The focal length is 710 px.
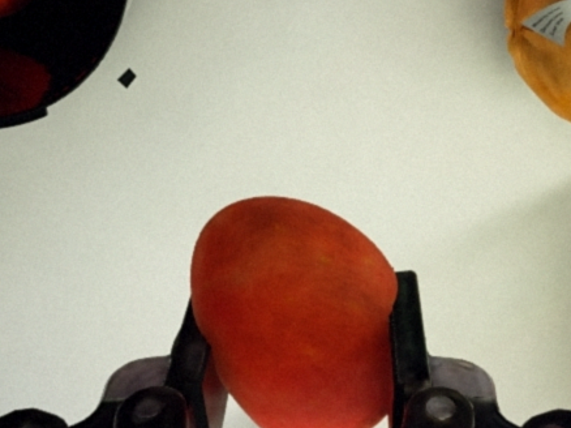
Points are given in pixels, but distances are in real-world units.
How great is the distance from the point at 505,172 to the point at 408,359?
0.790ft

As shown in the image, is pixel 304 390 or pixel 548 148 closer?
pixel 304 390

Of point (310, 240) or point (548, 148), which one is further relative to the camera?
point (548, 148)

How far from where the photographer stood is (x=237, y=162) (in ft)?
1.104

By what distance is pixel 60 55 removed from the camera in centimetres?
26.4

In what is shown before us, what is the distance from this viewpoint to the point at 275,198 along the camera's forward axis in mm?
149

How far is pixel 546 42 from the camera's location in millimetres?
255

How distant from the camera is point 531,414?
0.431 metres

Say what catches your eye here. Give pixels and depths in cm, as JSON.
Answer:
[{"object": "red toy fruit", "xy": [316, 320], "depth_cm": 13.2}]

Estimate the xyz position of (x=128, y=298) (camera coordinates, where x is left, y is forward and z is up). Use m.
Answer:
(0.079, 0.368, -0.043)

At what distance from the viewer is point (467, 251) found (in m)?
0.369

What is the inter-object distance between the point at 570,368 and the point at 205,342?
34.4 centimetres

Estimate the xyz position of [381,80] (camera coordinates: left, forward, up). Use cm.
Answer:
(-4.3, 32.2, 6.0)

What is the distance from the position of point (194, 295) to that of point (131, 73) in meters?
0.195

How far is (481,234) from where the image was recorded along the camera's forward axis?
0.365m

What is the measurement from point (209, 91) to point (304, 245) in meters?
0.196

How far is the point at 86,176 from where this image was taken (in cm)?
33.5
